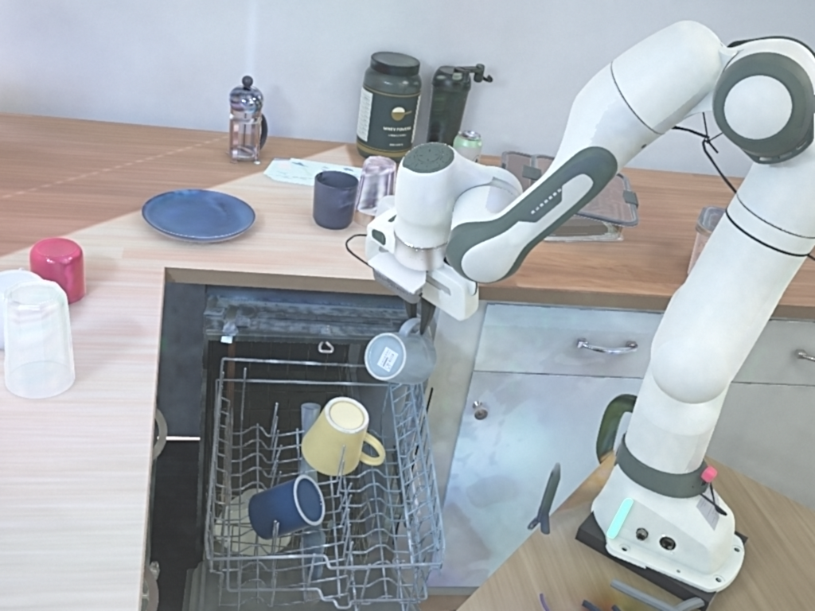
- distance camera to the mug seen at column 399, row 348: 4.7 feet
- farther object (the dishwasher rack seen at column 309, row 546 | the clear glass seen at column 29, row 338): the dishwasher rack
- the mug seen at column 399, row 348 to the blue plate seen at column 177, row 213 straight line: 1.9 feet
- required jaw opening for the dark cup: 0.3 feet
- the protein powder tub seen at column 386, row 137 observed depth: 6.8 feet
